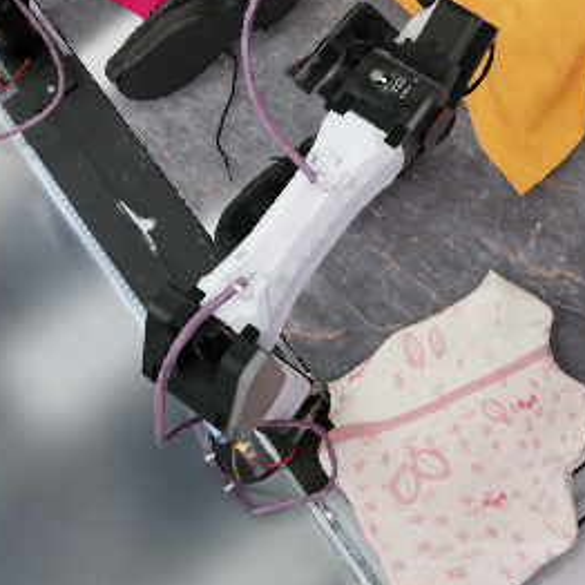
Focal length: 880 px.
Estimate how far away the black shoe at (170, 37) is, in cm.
113.9
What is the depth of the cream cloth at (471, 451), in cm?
91.2
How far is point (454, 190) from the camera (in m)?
1.085
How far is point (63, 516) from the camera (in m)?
1.015
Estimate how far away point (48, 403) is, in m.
1.055
